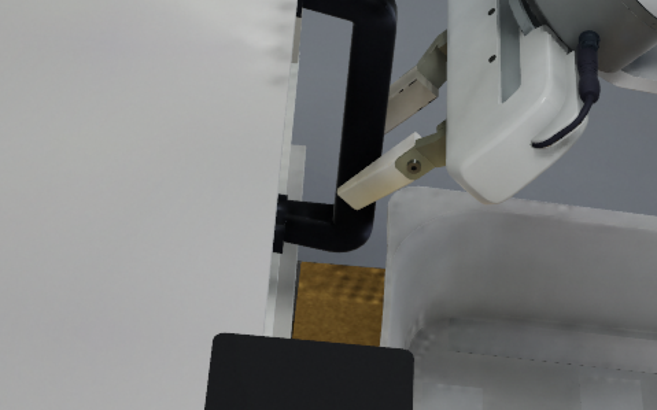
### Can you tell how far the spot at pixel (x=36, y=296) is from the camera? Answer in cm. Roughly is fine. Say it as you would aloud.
Ninety-one centimetres.

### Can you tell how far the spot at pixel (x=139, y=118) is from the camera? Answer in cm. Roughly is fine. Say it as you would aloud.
One hundred centimetres.

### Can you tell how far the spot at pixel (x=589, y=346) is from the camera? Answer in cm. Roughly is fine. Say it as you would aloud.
One hundred eighty-two centimetres.

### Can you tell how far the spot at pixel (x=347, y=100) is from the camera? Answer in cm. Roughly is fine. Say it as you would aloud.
One hundred thirty-three centimetres.

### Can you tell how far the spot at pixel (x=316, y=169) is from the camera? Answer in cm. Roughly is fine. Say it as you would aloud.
Two hundred twenty-eight centimetres.

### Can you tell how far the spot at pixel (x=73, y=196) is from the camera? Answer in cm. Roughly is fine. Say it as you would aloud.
Ninety-six centimetres.

